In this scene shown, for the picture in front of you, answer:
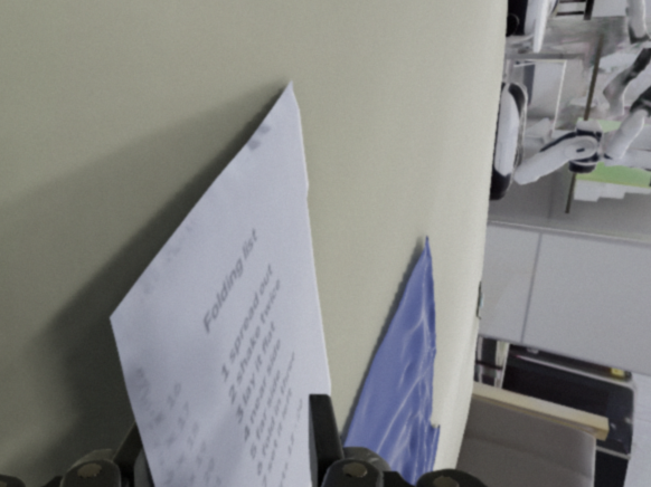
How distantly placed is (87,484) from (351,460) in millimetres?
57

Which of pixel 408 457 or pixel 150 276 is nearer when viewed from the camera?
pixel 150 276

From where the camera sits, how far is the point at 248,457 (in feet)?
0.607

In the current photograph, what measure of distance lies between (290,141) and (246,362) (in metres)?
0.096

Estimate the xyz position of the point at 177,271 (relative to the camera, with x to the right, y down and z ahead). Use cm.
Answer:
(-4.0, 0.8, 12.9)

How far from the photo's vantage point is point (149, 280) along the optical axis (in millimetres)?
119

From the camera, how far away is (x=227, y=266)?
160 millimetres

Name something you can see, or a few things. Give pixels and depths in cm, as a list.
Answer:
- paper (245, 410): 18.1 cm
- blue cloth (408, 340): 58.5 cm

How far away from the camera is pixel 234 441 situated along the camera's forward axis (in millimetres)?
171

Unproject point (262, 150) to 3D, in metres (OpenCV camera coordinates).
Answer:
(-0.024, -0.034, 0.183)

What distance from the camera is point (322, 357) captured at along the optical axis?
0.311m

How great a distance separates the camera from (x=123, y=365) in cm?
11.2

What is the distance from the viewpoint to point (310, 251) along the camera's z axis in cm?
26.7

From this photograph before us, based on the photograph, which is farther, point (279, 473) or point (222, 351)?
point (279, 473)

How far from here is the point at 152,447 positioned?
4.90 inches

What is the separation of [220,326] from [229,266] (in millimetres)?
19

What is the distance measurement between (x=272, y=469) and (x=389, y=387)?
0.333m

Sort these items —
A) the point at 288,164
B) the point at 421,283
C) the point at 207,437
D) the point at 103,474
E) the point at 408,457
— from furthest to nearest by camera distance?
the point at 408,457
the point at 421,283
the point at 288,164
the point at 207,437
the point at 103,474
